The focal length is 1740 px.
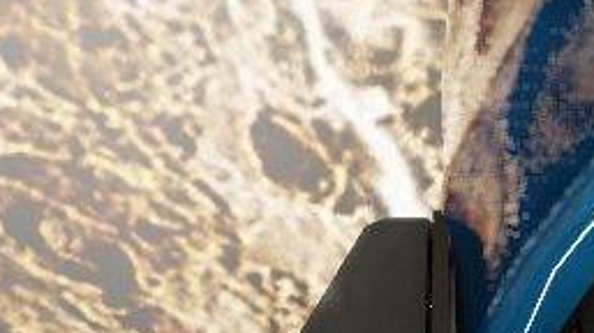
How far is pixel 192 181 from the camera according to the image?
9.18 inches

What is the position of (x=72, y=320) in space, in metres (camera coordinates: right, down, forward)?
(-0.032, 0.022, 0.252)

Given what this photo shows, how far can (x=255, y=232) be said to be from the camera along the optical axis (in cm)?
23.8

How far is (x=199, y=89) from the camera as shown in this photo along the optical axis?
0.22m

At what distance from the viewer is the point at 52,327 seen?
0.25 m

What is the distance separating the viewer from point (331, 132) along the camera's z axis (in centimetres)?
22.6

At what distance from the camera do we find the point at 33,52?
8.72 inches

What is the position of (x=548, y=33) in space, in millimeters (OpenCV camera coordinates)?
(12, -6, 80)

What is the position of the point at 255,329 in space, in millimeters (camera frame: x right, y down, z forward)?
(-6, 23, 250)

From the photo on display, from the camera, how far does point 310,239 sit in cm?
23.8

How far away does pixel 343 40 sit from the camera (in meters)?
0.22

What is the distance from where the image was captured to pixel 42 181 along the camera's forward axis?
0.23 metres
